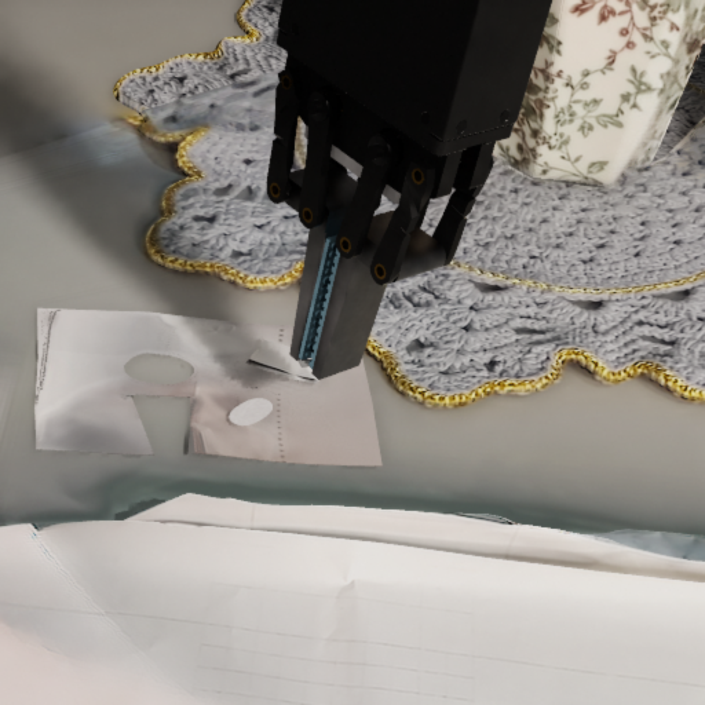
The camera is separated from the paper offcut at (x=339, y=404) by 747 millimeters.
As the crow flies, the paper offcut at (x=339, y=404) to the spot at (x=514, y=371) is 87 millimeters.
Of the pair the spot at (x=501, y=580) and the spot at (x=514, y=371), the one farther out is the spot at (x=514, y=371).
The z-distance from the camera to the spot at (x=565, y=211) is 895 millimeters.
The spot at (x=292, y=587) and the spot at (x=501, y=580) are 79 millimeters apart.
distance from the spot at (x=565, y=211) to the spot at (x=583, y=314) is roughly 93 millimeters
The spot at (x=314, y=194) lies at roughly 663 millimeters from the camera.
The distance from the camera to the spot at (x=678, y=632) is 635 millimeters.
